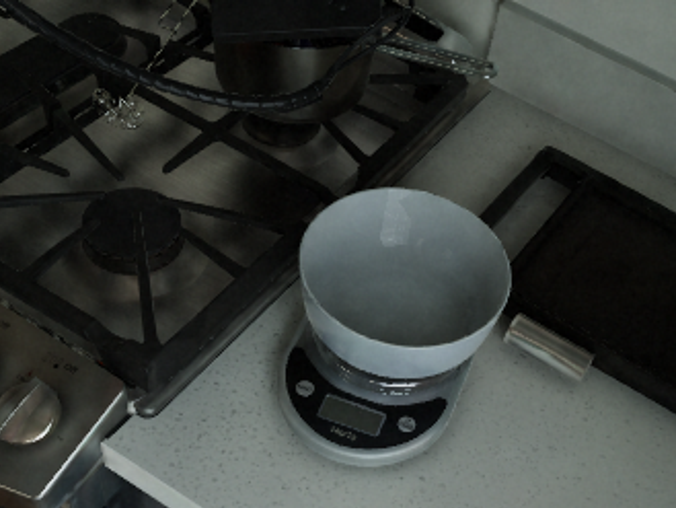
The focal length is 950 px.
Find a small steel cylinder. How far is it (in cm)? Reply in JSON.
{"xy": [576, 369], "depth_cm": 86.0}
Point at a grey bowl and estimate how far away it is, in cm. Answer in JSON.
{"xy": [370, 305], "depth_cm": 83.7}
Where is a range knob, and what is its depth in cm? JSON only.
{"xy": [21, 404], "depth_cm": 71.0}
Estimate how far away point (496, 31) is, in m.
1.105
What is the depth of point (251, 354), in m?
0.835
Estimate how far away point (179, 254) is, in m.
0.916
